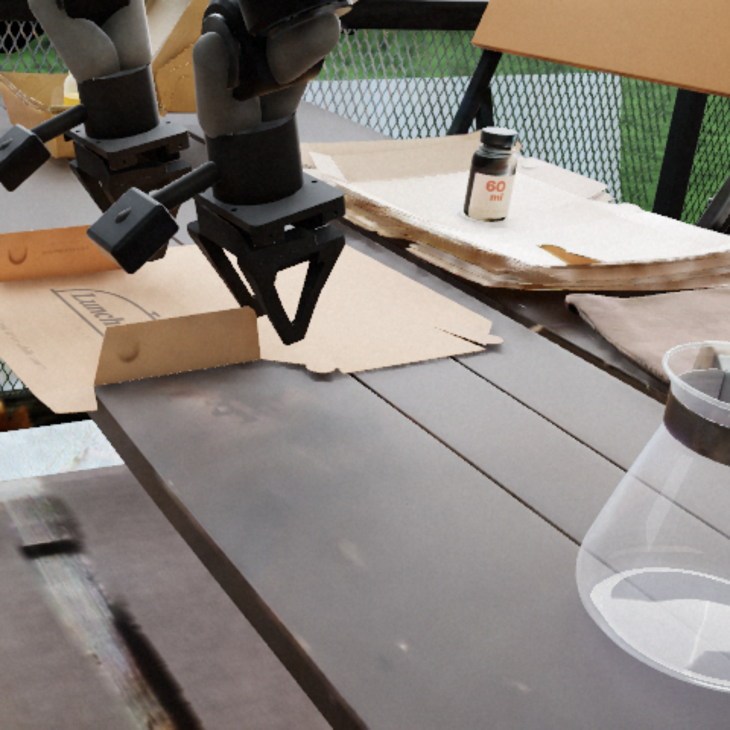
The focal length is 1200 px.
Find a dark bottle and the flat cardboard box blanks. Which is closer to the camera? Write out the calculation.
Dark bottle: at (487, 183), depth ≈ 107.0 cm
Flat cardboard box blanks: at (428, 175), depth ≈ 121.2 cm
Depths: 107.0 < 121.2
Closer to the camera: dark bottle
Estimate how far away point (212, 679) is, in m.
1.54
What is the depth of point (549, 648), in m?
0.53
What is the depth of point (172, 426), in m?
0.71
